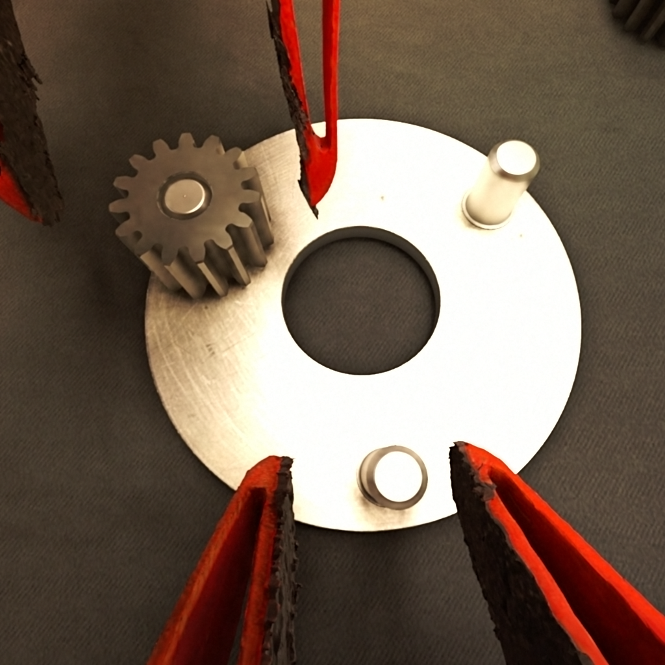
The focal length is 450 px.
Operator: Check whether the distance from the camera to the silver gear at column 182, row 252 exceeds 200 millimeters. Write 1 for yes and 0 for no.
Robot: 0
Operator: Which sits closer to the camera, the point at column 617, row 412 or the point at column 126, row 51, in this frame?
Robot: point at column 617, row 412
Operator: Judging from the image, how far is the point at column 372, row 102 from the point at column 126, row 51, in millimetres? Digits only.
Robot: 103
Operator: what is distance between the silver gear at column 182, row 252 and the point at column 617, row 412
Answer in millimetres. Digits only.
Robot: 138
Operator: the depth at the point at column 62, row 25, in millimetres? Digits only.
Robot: 186
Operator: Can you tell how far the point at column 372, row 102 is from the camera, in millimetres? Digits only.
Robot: 173
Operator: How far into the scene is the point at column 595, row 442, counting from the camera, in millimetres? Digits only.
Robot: 135
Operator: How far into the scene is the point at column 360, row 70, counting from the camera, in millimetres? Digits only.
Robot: 177
